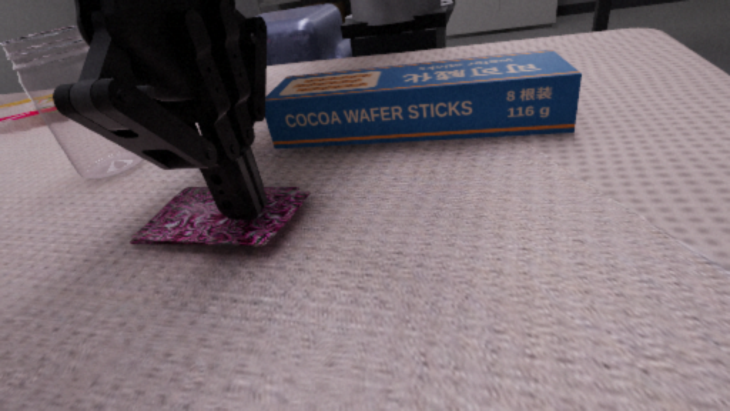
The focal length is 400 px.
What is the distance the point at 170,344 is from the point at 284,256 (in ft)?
0.209

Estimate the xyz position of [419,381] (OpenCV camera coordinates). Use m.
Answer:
(0.019, 0.060, 0.136)

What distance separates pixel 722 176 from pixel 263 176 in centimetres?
26.6

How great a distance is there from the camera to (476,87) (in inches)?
10.11

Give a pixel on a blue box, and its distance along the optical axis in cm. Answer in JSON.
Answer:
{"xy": [488, 93], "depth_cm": 25.7}

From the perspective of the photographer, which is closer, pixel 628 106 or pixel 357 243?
pixel 357 243

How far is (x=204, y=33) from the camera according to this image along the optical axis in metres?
0.167

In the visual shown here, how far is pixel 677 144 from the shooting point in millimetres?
231

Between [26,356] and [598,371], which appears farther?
[26,356]

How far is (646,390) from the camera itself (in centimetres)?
12.1

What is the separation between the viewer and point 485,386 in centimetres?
13.1

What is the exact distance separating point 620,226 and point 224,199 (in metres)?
0.194

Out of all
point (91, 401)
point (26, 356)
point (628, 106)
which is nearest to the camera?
point (91, 401)

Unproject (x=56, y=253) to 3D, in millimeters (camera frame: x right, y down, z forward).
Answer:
(-188, 29, 244)

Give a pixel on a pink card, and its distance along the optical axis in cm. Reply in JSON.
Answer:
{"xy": [157, 216], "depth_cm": 25.0}

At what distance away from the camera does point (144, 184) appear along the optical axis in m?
0.306

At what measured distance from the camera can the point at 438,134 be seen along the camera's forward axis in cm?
28.1

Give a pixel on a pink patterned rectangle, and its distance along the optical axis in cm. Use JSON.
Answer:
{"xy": [194, 227], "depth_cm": 22.7}

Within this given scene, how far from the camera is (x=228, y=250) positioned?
0.217 m
